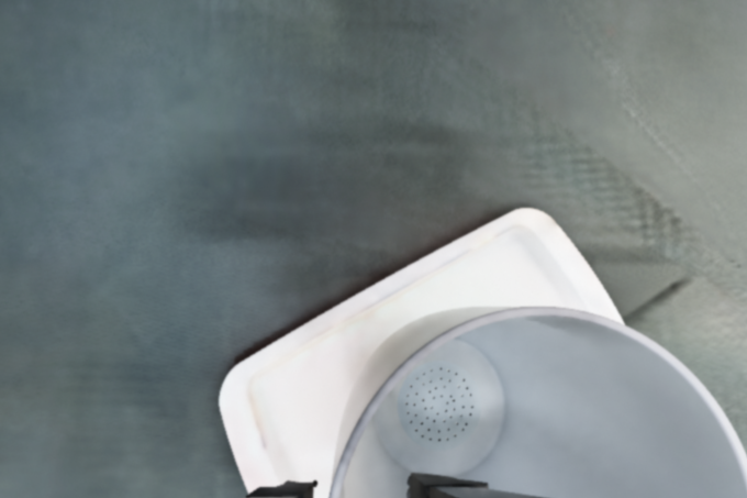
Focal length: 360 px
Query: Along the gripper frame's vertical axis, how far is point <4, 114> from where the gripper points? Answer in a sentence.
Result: For the arm to point straight at point <4, 114>, its up/down shift in the gripper frame is 0.163 m up.
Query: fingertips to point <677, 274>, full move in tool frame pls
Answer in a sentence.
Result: Move the gripper 0.202 m to the right, 0.072 m up and 0.103 m forward.
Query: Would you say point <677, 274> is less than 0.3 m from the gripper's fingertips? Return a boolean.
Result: true
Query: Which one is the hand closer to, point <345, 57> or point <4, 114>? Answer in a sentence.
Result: Go with point <345, 57>.
